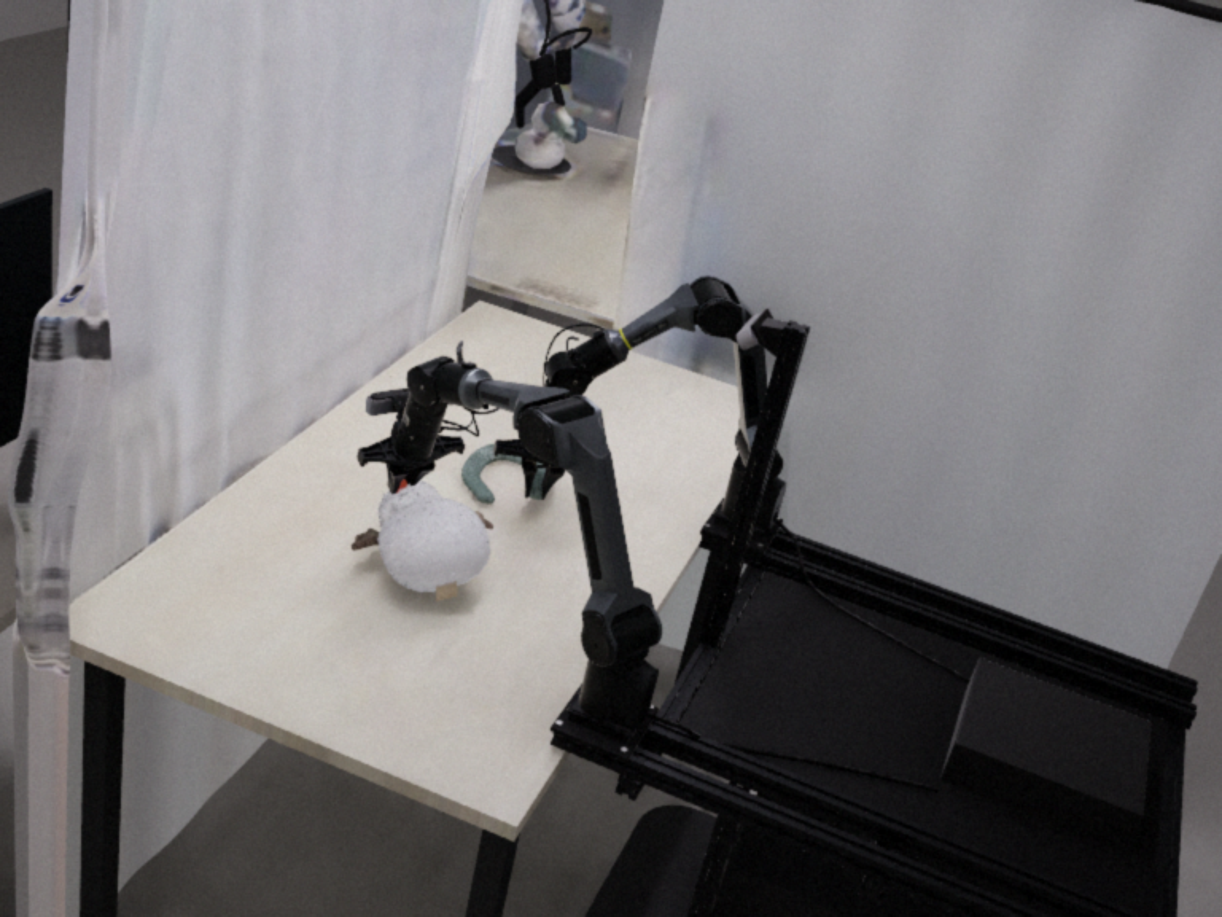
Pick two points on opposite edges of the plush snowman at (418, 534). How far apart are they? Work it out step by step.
Real size: about 18.8 cm
Edges: (378, 509), (480, 573)
Apparent size = sqrt((480 - 378)^2 + (573 - 509)^2) = 120 px
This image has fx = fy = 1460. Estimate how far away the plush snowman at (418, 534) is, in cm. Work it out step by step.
Depth = focal length * real size / apparent size = 1460 * 18.8 / 120 = 228.7 cm
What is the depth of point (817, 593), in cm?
238.1
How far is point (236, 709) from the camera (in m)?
1.901
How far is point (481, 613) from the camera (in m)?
2.183
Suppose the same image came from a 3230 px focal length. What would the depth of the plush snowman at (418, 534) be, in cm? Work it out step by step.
Depth = focal length * real size / apparent size = 3230 * 18.8 / 120 = 506.0 cm
